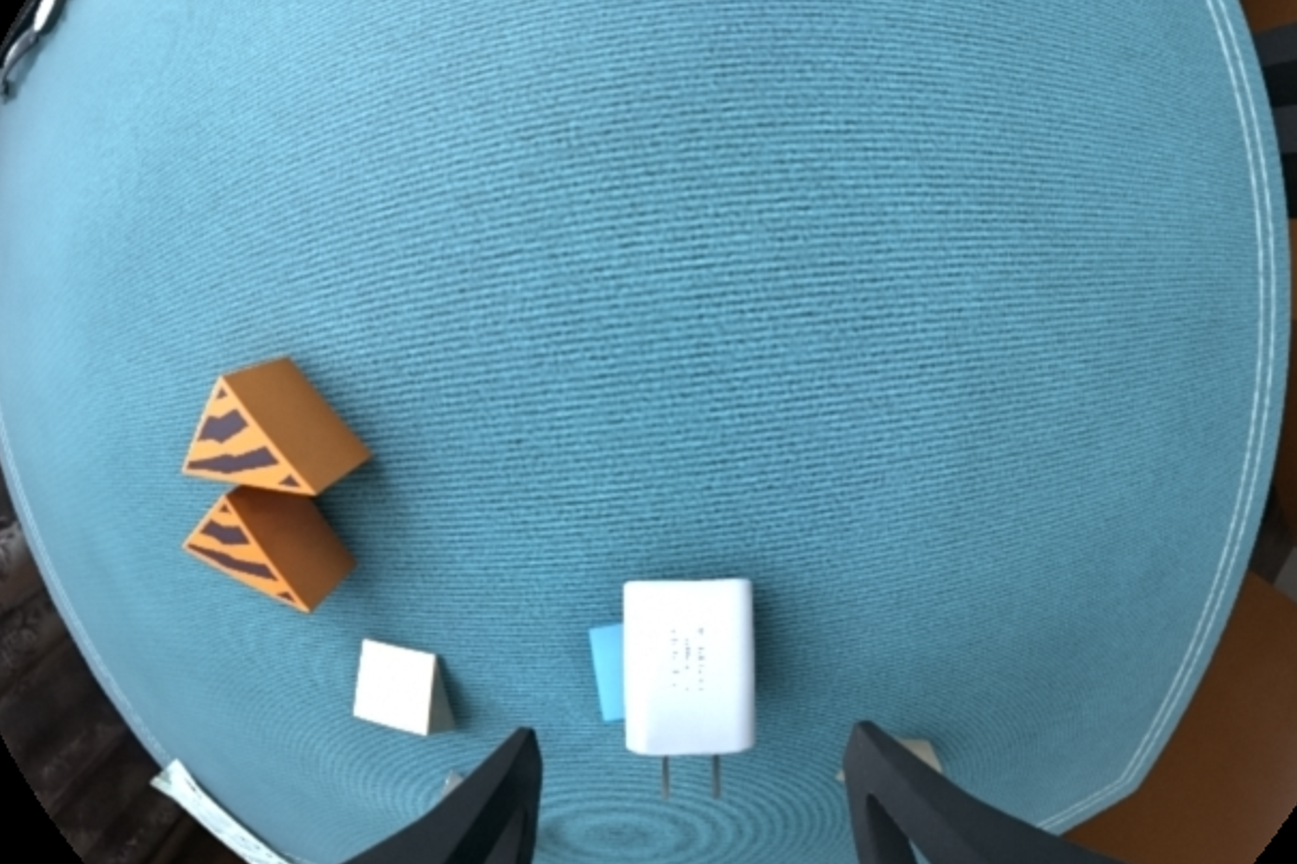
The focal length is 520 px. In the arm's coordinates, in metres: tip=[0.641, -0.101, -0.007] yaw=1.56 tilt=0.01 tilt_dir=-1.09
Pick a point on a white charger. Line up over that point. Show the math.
White charger: at (691, 676)
Spot straight below the gripper: (692, 668)
Gap right in the image ≈ 0.000 m
Gap up in the image ≈ -0.001 m
Image right, in the arm's axes = (cos(yaw), sin(yaw)) = (cos(1.56), sin(1.56)) = (0.011, 1.000)
Image up, in the arm's axes = (-sin(yaw), cos(yaw)) = (-1.000, 0.011)
Move = gap right × image right + gap up × image up = 0.000 × (0.011, 1.000) + (-0.001) × (-1.000, 0.011) = (0.001, 0.000) m
Goal = tip + move = (0.641, -0.101) + (0.001, 0.000) = (0.642, -0.101) m
Length of the move = √(0.001² + 0.000²) = 0.001 m
Lined up to begin with (within 0.02 m)? 0.001 < 0.02, so yes
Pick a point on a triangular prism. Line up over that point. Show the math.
Triangular prism: at (397, 678)
Spot straight below the gripper: (692, 668)
Gap right in the image ≈ -0.096 m
Gap up in the image ≈ -0.038 m
Image right, in the arm's axes = (cos(yaw), sin(yaw)) = (cos(1.56), sin(1.56)) = (0.011, 1.000)
Image up, in the arm's axes = (-sin(yaw), cos(yaw)) = (-1.000, 0.011)
Move = gap right × image right + gap up × image up = -0.096 × (0.011, 1.000) + (-0.038) × (-1.000, 0.011) = (0.037, -0.096) m
Goal = tip + move = (0.641, -0.101) + (0.037, -0.096) = (0.678, -0.197) m
Length of the move = √(0.037² + (-0.096)²) = 0.103 m
Lined up to begin with (within 0.02 m)? 0.103 ≥ 0.02, so no
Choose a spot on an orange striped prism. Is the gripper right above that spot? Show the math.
Orange striped prism: at (245, 543)
Spot straight below the gripper: (692, 668)
Gap right in the image ≈ -0.121 m
Gap up in the image ≈ 0.022 m
Image right, in the arm's axes = (cos(yaw), sin(yaw)) = (cos(1.56), sin(1.56)) = (0.011, 1.000)
Image up, in the arm's axes = (-sin(yaw), cos(yaw)) = (-1.000, 0.011)
Move = gap right × image right + gap up × image up = -0.121 × (0.011, 1.000) + 0.022 × (-1.000, 0.011) = (-0.023, -0.121) m
Goal = tip + move = (0.641, -0.101) + (-0.023, -0.121) = (0.618, -0.222) m
Length of the move = √((-0.023)² + (-0.121)²) = 0.123 m
Lined up (within 0.02 m)? 0.123 ≥ 0.02, so no
